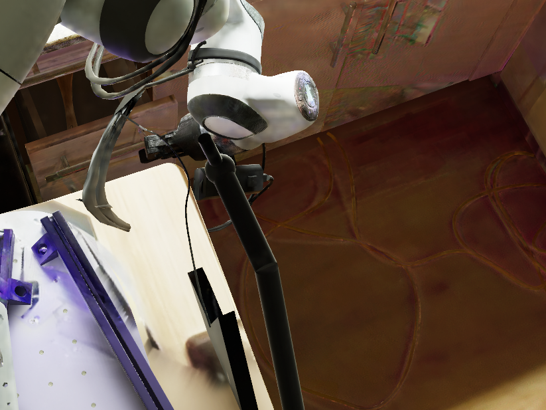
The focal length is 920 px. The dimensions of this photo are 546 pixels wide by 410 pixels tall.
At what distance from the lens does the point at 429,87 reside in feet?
7.117

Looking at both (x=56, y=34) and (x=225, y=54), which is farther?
(x=56, y=34)

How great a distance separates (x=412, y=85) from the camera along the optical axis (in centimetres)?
211.4

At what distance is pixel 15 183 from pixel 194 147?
33.1 centimetres

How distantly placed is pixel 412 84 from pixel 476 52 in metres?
0.163

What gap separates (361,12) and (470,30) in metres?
0.386

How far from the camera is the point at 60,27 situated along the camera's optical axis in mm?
1316

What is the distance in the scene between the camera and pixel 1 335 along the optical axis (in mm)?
1087

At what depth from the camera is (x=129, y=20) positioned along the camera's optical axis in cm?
80.5

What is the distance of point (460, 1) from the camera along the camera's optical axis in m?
1.824

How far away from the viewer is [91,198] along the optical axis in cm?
112.8

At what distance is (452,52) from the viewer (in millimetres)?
2040

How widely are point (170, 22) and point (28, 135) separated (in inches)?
41.86

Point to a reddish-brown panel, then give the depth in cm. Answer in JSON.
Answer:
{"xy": [412, 27], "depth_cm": 183.9}

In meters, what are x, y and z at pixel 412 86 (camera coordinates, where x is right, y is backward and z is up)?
(0.323, -2.117, 0.274)

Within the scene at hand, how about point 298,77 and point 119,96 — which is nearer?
point 119,96

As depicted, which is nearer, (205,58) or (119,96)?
(119,96)

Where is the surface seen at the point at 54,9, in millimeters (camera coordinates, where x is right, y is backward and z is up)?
(-184, -782, 164)
